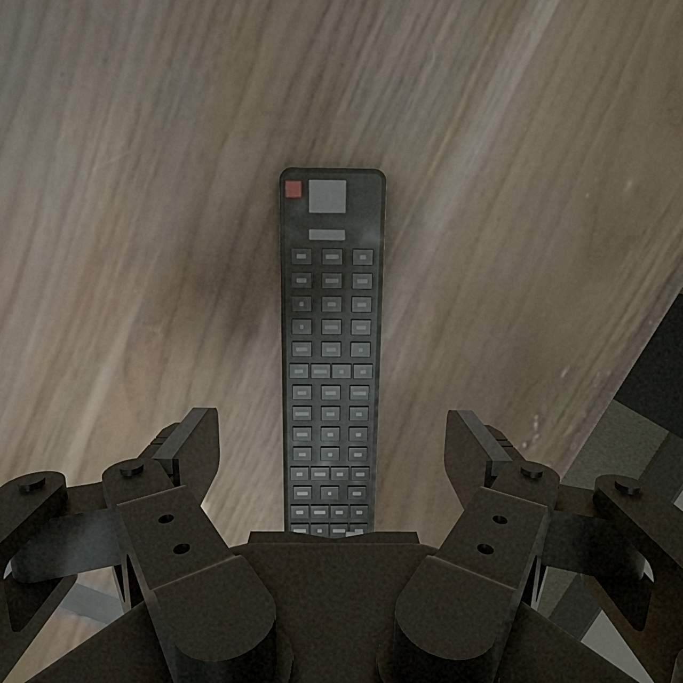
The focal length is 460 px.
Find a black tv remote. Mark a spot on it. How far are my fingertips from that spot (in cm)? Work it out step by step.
Where the fingertips would meet: pixel (332, 433), depth ≈ 15.1 cm
Black tv remote: pixel (337, 277), depth ≈ 17.8 cm
Forward = object depth - fingertip depth = 17.8 - 15.1 = 2.7 cm
Right of the fingertips ≈ 0.1 cm
Down from the fingertips ≈ -5.5 cm
Straight-line distance = sqrt(forward^2 + right^2 + down^2) = sqrt(2.7^2 + 0.1^2 + (-5.5)^2) = 6.1 cm
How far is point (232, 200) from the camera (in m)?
0.190
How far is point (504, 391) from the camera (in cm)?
21.1
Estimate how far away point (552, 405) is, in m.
0.213
